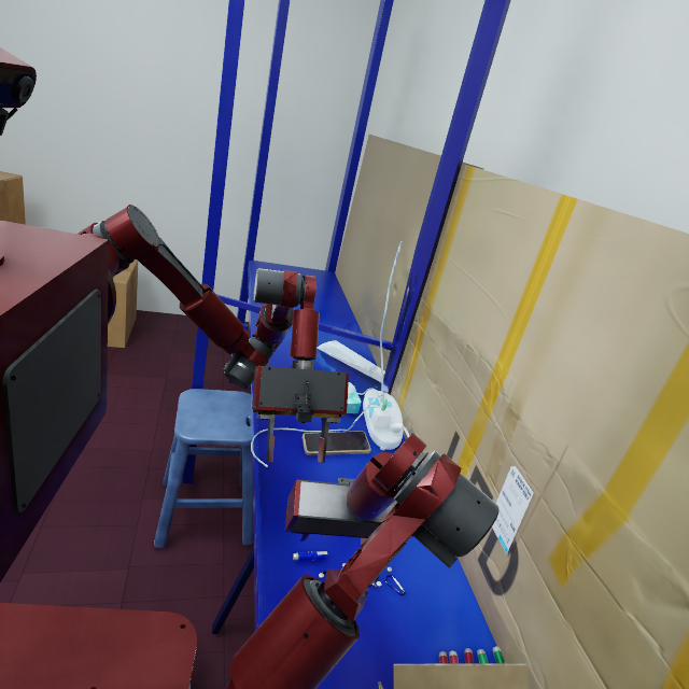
(1) Work out how far the surface at (339, 550) is from the camera's viewpoint.
Solution: approx. 89.9 cm
(2) Looking at this photo, is the long white slab at (352, 361) farther from the camera than the phone at (356, 444)?
Solution: yes
(3) Relative to the camera, is the surface at (295, 276) nearer than the light blue stool at (212, 415)?
Solution: yes
(4) how far is it the light blue stool at (212, 415) to the long white slab at (352, 361)
Solution: approx. 51.4 cm
(5) Estimate depth: the surface at (539, 173).
Solution: approx. 133.1 cm
(6) Depth-wise, which is further back, the surface at (229, 15) or the surface at (631, 106)?
Solution: the surface at (229, 15)
(7) Which one is less deep in the scene, the surface at (482, 352) or the surface at (558, 622)?
Solution: the surface at (558, 622)
(8) Q: distance between the phone at (356, 444) and the surface at (631, 106)?
Solution: approx. 98.0 cm
